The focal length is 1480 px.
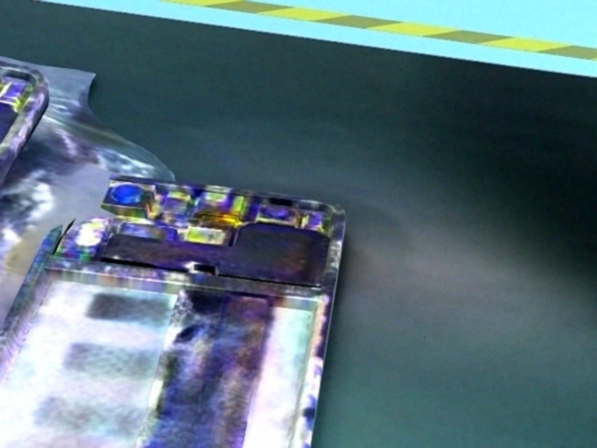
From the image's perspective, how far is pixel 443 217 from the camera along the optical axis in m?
0.416

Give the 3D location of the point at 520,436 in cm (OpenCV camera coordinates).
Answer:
(5.0, 4.8, 33.6)

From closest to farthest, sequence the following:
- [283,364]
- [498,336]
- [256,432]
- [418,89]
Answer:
[256,432] < [283,364] < [498,336] < [418,89]

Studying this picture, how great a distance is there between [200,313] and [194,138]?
0.321ft

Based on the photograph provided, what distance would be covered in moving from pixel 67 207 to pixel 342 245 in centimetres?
7.4

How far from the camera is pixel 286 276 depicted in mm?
371

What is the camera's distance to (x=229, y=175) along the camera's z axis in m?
0.428

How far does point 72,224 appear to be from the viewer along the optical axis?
38.5 centimetres

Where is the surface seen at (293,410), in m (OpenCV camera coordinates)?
(-0.001, 0.042, 0.331)

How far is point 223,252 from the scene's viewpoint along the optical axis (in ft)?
1.241

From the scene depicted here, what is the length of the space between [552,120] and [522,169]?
36mm

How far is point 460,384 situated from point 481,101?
0.152 metres

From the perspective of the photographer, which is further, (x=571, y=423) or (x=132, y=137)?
(x=132, y=137)

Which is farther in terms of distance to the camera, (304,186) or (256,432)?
(304,186)

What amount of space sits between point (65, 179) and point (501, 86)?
0.537 ft

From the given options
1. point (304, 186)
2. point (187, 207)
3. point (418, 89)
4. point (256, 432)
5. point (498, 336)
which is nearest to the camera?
point (256, 432)

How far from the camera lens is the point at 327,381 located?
0.348m

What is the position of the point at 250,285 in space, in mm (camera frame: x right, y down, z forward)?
(-12, 15, 367)

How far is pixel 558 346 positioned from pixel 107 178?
130 millimetres

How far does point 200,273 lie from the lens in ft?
1.224

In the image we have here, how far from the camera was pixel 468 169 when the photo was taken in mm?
441

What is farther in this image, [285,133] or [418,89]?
[418,89]

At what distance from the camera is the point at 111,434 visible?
320mm
